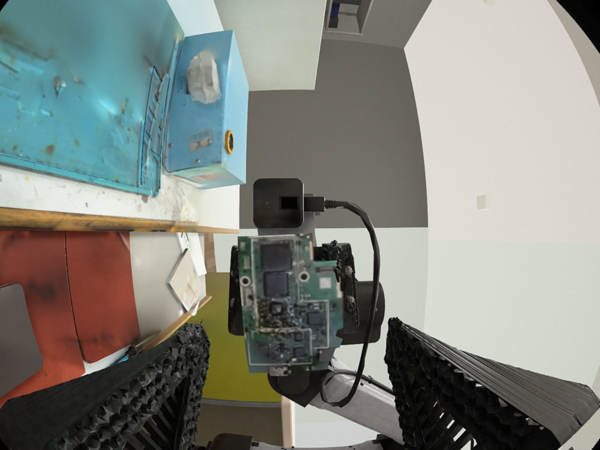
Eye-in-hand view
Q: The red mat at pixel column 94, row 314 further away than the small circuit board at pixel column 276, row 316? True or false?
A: true
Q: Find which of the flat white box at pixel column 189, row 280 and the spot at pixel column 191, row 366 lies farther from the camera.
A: the flat white box at pixel column 189, row 280
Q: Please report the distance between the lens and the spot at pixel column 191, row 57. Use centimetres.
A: 29.0 centimetres
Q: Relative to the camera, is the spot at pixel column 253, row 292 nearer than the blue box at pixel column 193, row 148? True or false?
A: true
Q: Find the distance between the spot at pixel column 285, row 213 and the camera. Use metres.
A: 0.205 metres
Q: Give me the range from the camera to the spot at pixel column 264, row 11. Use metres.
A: 0.426 metres
